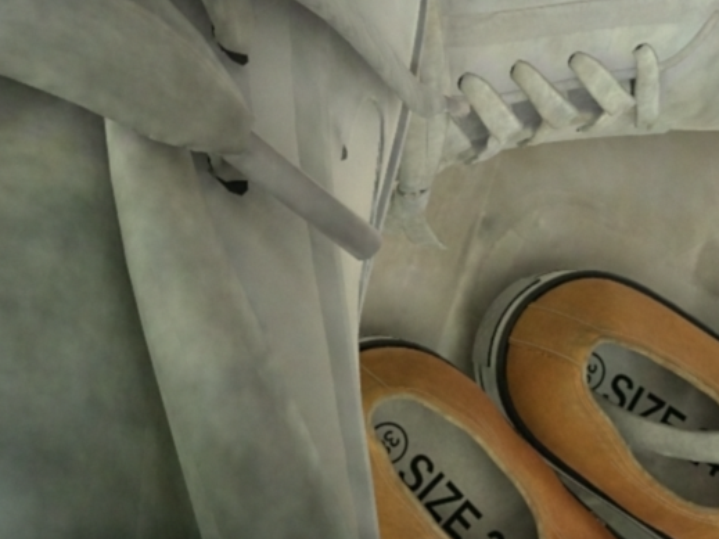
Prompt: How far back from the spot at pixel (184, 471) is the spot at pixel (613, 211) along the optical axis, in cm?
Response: Close to 30.5 centimeters.

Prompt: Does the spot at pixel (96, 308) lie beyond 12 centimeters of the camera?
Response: Nope.

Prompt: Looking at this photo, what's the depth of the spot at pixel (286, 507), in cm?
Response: The camera is 6.2 centimeters from the spot at pixel (286, 507).

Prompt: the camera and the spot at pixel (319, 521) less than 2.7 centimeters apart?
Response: Nope.

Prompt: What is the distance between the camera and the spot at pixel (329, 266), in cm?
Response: The depth is 8.1 centimeters.

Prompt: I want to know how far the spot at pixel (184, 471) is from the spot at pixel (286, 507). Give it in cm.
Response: I'd say 0.7 centimeters.

